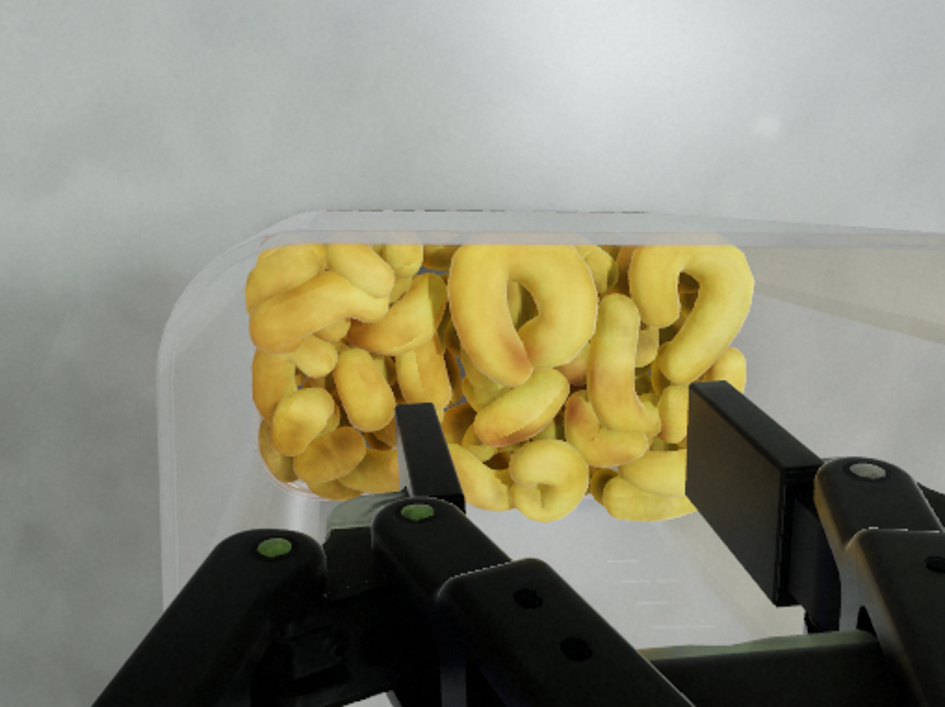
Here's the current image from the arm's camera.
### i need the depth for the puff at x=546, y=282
10.0 inches

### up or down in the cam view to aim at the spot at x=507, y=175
up

